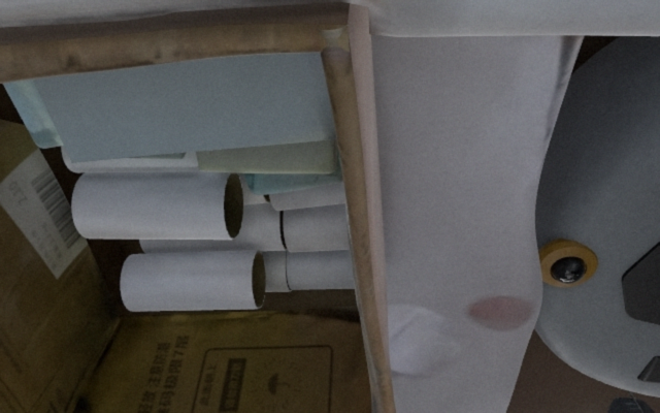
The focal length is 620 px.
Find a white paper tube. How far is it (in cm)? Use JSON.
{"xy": [180, 275], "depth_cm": 45.0}
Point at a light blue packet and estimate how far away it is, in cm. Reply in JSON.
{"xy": [28, 100], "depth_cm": 29.5}
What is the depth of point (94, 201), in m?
0.400
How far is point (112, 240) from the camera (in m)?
0.530
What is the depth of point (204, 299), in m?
0.450
